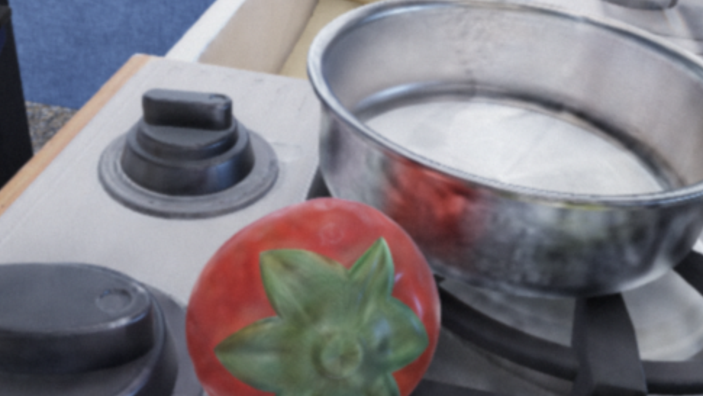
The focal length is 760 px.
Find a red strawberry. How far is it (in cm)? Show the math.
Location: (296, 293)
Edges: (193, 364), (436, 282)
Span in the image = √((436 − 193)² + (364 − 282)²) = 256 px
True span ≈ 4.0 cm
Distance from the camera = focal length × true span ÷ span in the image = 760 × 4.0 ÷ 256 = 11.9 cm
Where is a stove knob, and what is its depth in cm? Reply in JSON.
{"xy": [54, 325], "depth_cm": 13.0}
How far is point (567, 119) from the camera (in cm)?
21.3
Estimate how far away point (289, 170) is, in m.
0.216
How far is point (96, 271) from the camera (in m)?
0.143
